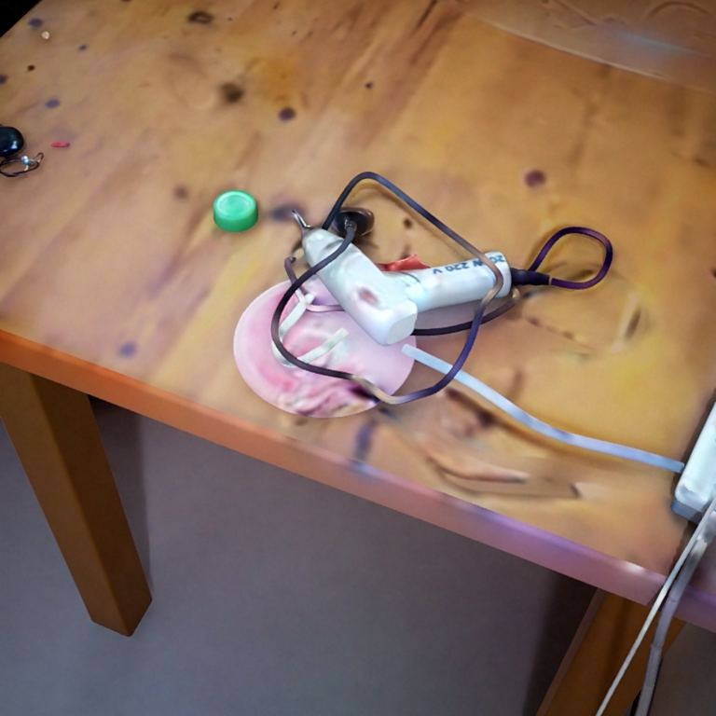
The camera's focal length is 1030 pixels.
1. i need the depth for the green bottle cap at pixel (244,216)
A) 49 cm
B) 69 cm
B
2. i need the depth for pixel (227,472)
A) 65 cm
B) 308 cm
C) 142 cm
C
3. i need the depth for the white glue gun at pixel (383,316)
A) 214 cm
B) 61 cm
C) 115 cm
B
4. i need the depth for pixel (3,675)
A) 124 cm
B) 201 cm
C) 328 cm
A
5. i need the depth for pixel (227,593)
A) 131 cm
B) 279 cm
A
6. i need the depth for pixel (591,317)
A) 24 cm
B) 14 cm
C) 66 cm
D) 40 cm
C
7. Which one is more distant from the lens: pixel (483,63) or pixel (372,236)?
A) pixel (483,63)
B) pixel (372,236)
A
